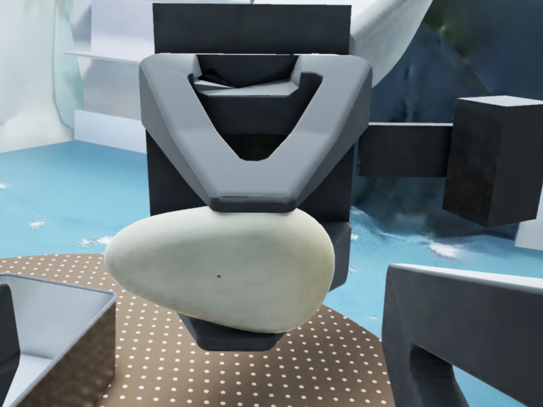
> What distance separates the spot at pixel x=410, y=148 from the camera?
20.3 cm.
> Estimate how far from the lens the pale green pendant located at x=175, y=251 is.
9.4 cm.
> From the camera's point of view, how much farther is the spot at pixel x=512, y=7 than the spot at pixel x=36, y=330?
86.1 cm.
